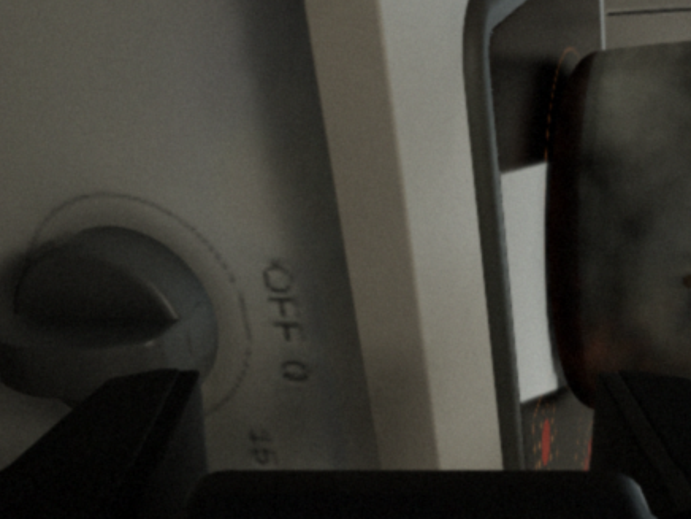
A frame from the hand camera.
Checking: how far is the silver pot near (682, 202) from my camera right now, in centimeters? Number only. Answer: 22.0
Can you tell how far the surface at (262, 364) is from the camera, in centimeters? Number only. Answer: 18.4
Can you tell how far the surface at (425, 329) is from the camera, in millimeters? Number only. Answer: 156
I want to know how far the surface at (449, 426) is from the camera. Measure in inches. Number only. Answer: 6.7
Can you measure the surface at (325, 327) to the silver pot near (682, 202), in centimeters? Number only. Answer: 10.1
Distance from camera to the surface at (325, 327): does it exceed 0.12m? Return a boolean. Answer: True
